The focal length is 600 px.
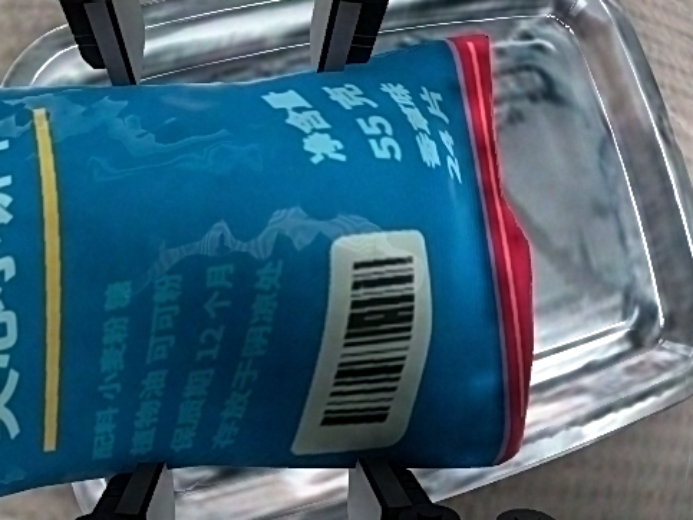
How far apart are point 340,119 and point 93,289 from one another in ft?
0.21

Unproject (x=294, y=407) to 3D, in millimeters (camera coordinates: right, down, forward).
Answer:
(-11, 32, 130)

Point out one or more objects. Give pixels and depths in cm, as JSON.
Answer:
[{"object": "blue snack package", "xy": [365, 276], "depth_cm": 12.3}]

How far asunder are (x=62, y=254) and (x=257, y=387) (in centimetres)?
5.1

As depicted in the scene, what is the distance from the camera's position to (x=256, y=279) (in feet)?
0.39

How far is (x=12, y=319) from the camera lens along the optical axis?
119mm

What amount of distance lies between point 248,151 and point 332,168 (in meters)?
0.02

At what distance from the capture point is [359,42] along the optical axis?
0.475ft

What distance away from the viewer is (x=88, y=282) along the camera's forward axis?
0.12m

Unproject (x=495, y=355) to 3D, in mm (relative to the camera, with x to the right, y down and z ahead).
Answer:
(38, 23, 148)

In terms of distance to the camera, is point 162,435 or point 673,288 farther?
point 673,288

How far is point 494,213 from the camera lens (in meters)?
0.15

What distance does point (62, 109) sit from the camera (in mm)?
135

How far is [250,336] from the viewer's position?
120 mm

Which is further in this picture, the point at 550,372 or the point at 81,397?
the point at 550,372

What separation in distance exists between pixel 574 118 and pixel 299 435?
0.18 meters

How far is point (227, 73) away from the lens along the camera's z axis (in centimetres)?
20.9

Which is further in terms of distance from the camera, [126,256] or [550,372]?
[550,372]
